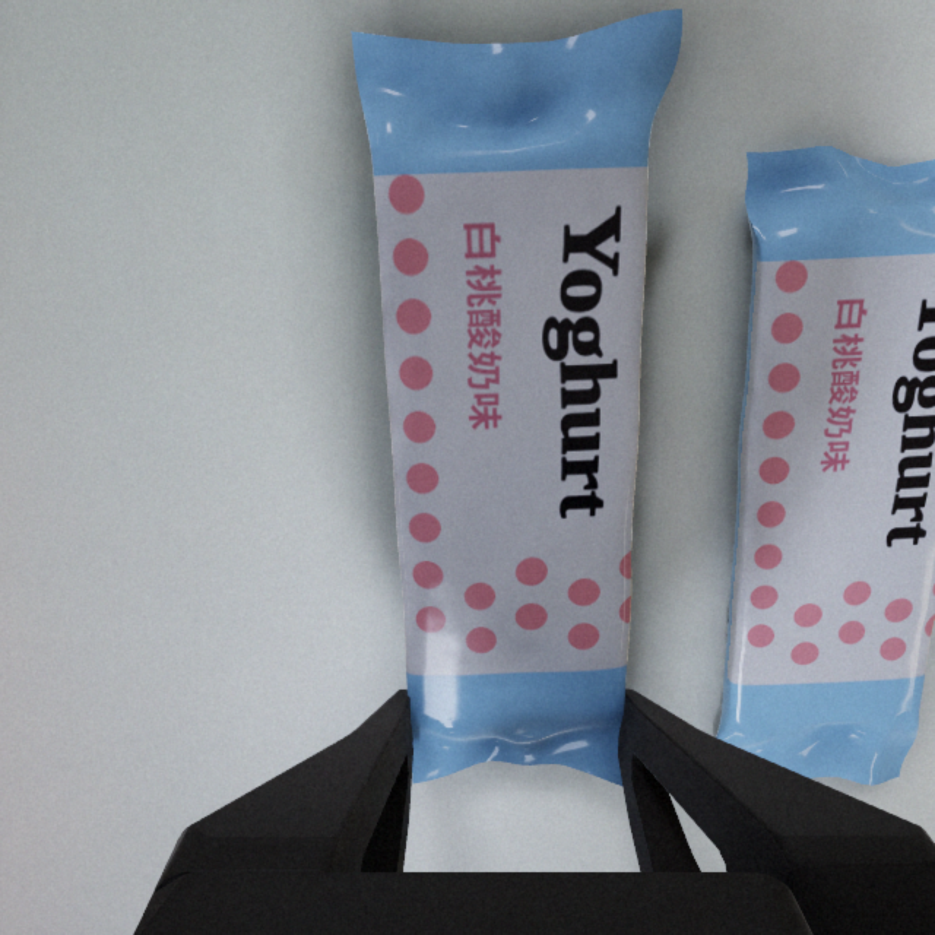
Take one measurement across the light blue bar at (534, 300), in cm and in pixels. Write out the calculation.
Actual size: about 14.0 cm
Edge pixels: (517, 42), (567, 766)
Size in the image = sqrt((567 - 517)^2 + (766 - 42)^2) = 726 px
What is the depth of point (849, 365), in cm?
14.6
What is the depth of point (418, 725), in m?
0.155
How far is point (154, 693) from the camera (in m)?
0.179
